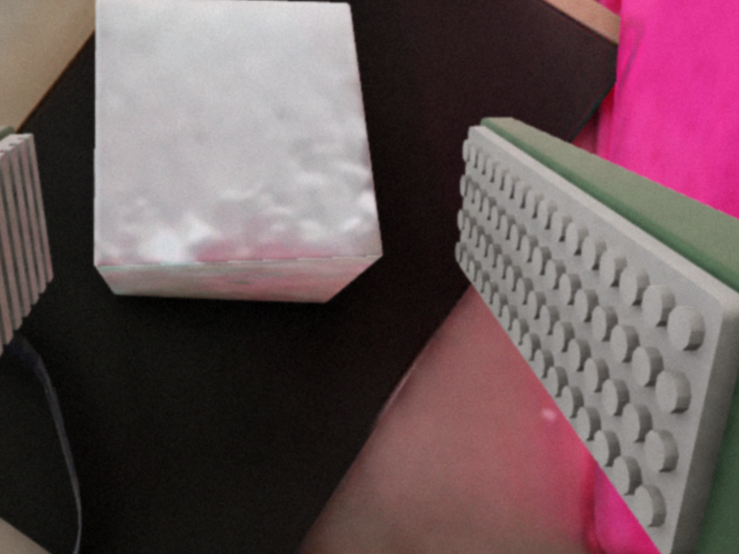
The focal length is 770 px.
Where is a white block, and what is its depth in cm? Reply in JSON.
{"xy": [275, 114], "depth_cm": 13.9}
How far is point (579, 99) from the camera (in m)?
0.19
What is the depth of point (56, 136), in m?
0.18
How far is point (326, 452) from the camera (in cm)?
18.0
